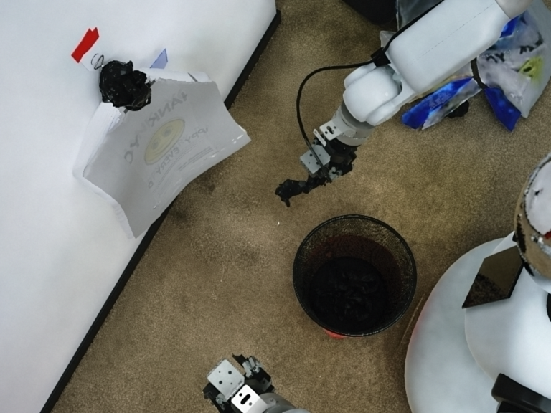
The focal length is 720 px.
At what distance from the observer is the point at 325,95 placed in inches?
69.78

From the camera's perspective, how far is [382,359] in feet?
5.22

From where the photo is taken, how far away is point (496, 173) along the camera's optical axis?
1697mm

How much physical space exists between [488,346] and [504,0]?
1.749ft

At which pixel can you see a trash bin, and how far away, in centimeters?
[333,251], 158.7 centimeters

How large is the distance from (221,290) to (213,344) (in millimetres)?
123

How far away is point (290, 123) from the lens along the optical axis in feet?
5.76

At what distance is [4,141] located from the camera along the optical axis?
99.4 cm

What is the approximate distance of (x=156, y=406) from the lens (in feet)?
5.21

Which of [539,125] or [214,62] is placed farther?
[539,125]

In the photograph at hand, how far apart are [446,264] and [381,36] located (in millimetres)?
557

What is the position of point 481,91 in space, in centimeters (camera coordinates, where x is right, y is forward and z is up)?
(50.3, 175.6, 28.1)

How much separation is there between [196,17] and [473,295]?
0.76 metres

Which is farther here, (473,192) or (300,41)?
(300,41)

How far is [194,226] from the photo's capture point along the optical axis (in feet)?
5.57

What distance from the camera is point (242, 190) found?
1.72m

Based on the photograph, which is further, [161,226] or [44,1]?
[161,226]

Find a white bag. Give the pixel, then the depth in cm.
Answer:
(160, 154), 137.8 cm

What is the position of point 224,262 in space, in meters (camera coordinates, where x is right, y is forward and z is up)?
(-0.117, 1.670, -0.129)
